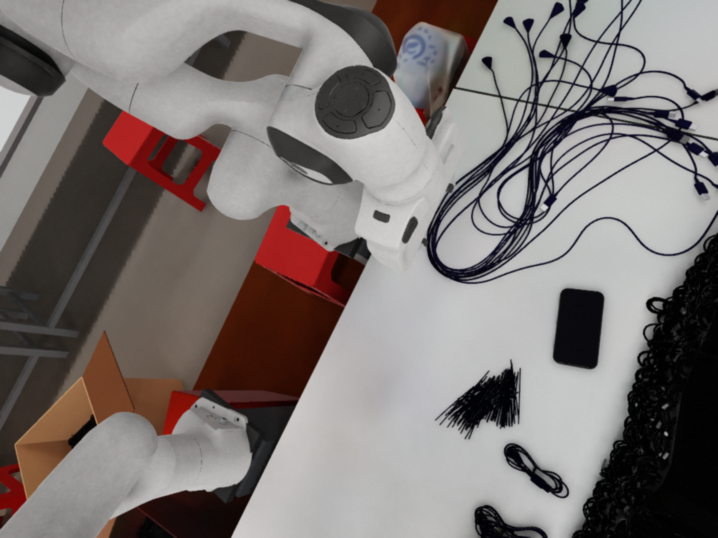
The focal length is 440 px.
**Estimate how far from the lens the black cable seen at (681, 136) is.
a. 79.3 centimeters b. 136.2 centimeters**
a

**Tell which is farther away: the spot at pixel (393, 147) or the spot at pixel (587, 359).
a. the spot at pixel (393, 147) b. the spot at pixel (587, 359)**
b

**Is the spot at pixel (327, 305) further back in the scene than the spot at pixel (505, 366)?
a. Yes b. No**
a

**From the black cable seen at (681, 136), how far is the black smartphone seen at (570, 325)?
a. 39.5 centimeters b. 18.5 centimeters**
a

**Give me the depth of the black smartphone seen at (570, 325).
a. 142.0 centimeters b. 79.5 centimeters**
b

